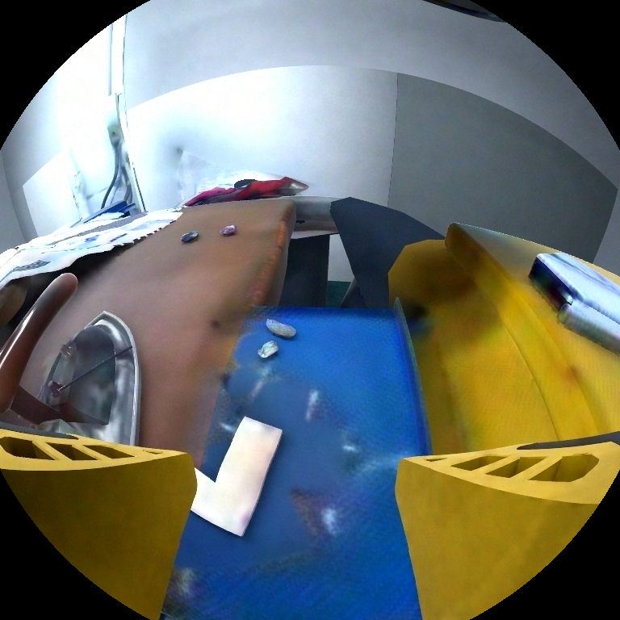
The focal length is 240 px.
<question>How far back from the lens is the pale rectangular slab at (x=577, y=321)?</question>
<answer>About 13.2 centimeters</answer>
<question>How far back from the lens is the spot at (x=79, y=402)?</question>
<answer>About 10.7 centimeters</answer>
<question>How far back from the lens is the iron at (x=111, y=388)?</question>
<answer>About 13.4 centimeters</answer>
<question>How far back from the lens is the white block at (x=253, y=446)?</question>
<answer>About 13.1 centimeters</answer>
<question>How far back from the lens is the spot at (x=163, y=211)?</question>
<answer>About 52.2 centimeters</answer>
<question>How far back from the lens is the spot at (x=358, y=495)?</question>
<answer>About 11.2 centimeters</answer>
